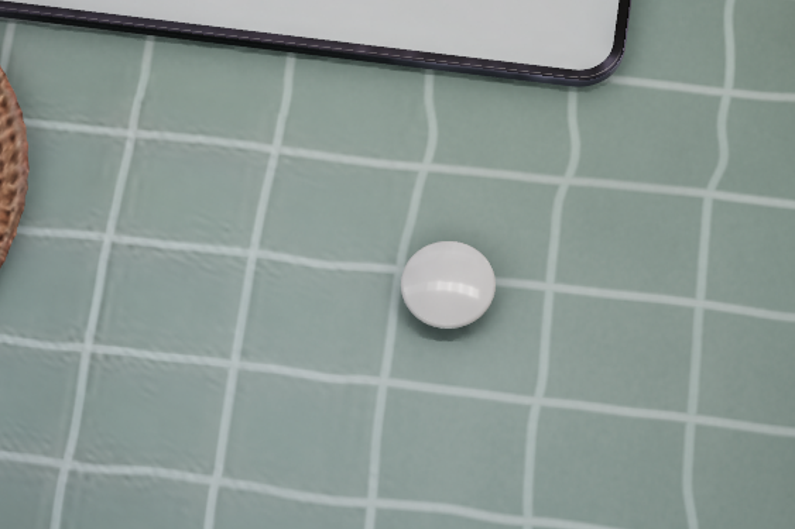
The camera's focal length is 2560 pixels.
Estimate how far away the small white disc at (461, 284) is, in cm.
79.0
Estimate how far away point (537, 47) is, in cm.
83.8
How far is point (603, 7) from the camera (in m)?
0.843
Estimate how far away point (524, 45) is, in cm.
83.8
